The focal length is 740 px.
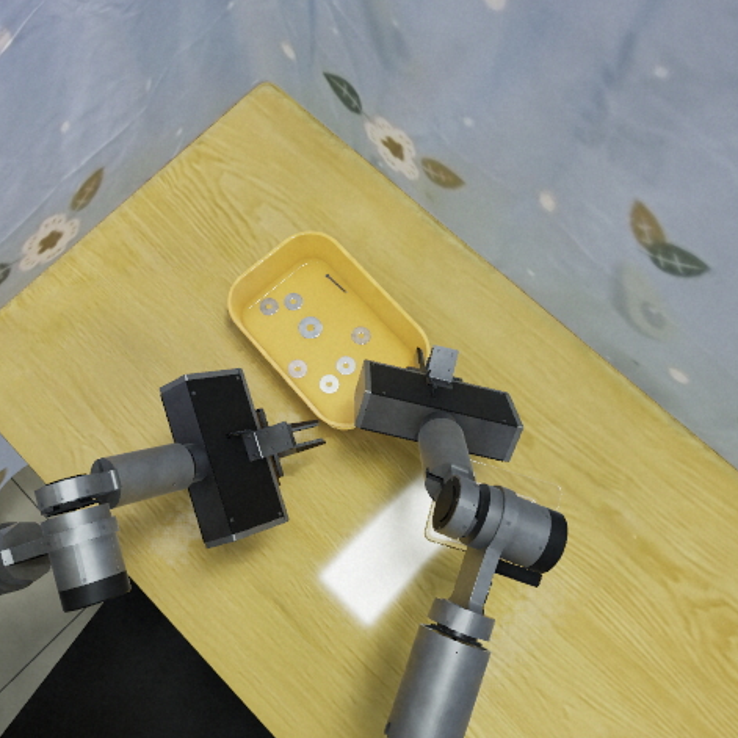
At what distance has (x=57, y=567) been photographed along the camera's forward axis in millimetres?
533

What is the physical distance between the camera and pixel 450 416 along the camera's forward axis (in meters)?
0.727

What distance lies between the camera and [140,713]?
1.175 metres

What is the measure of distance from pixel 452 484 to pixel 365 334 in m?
0.373

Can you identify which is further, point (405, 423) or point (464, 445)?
point (405, 423)

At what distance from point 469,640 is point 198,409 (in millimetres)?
307

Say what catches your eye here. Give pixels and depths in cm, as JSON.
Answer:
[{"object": "yellow plastic tray", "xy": [303, 273], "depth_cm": 97.0}]

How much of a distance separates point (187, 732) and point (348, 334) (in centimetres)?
73.4

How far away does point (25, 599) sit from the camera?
151.9 cm

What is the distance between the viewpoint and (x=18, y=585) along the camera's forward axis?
0.603 metres

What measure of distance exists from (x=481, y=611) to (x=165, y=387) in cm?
34.8

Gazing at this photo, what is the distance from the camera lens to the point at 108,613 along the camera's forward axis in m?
1.219

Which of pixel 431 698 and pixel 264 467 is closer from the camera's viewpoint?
pixel 431 698

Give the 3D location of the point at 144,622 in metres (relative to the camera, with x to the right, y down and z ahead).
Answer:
(-0.385, 0.438, 1.218)

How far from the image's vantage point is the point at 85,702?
1.175 metres

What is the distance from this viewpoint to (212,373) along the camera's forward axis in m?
0.698

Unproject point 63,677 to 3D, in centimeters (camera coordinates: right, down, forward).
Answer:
(-51.7, 52.4, 118.4)

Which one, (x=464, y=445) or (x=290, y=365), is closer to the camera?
(x=464, y=445)
